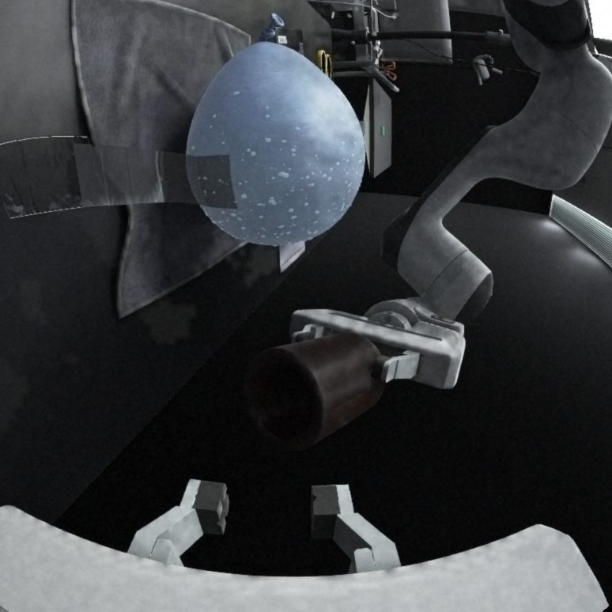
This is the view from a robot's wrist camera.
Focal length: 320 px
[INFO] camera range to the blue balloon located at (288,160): 21.9 centimetres
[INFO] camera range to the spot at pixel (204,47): 26.2 centimetres
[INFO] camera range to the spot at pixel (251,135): 21.1 centimetres
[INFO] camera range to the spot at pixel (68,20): 11.7 centimetres
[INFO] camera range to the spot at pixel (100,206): 21.5 centimetres
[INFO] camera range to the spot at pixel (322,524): 10.0 centimetres
